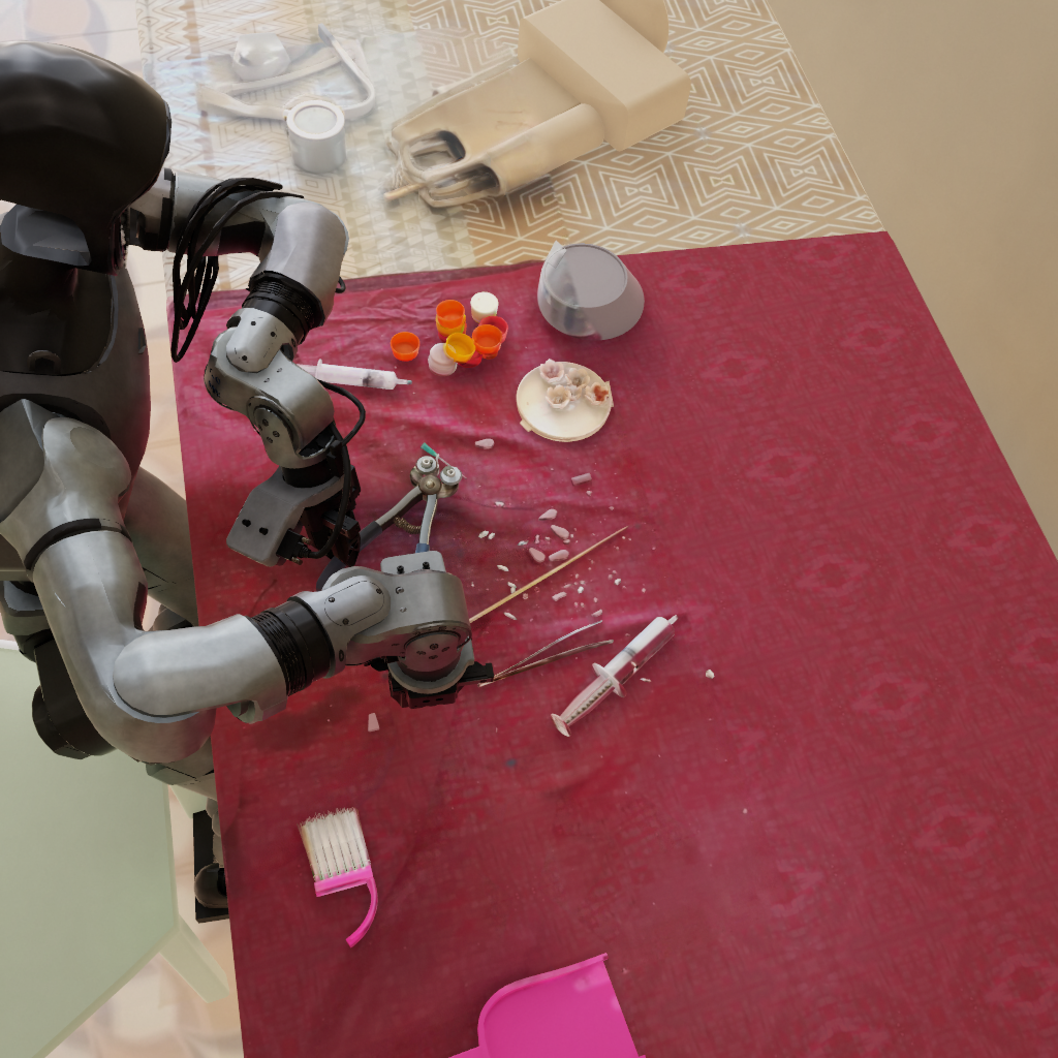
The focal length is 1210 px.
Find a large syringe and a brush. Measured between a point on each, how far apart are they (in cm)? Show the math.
Large syringe: at (605, 679), depth: about 104.1 cm
Brush: at (337, 836), depth: about 96.7 cm
Offset across the image: about 24.9 cm
Depth offset = 104.1 - 96.7 = 7.4 cm
Total distance = sqrt(offset across the image^2 + depth offset^2) = sqrt(24.9^2 + 7.4^2) = 26.0 cm
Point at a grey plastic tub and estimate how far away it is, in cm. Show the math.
Pixel: (599, 280)
Edges: (539, 282), (643, 303)
Span in the image = sqrt((643 - 539)^2 + (303 - 282)^2) = 106 px
True span: about 11.6 cm
Distance from the camera = focal length * true span / span in the image = 1210 * 11.6 / 106 = 132.4 cm
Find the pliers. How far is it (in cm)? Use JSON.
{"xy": [427, 492], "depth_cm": 113.2}
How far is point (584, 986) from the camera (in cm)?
92.8
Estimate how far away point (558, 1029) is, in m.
0.911
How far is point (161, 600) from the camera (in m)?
1.422
